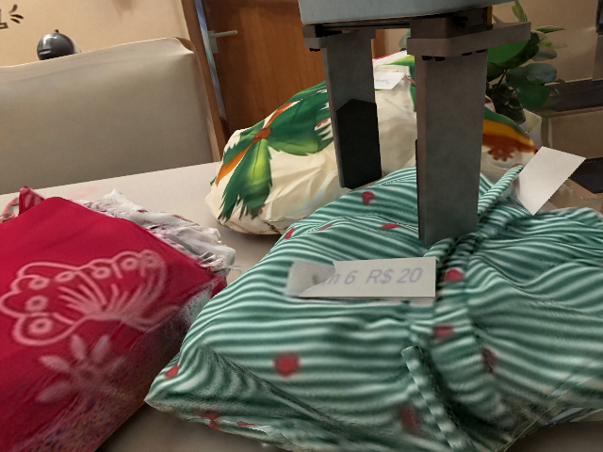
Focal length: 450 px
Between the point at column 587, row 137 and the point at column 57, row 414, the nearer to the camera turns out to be the point at column 57, row 414.
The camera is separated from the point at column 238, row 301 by 0.209 m.
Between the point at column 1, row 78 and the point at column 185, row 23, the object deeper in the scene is the point at column 185, row 23.
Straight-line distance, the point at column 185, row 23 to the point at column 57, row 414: 1.866 m.
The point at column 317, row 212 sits 0.315 m from the camera.
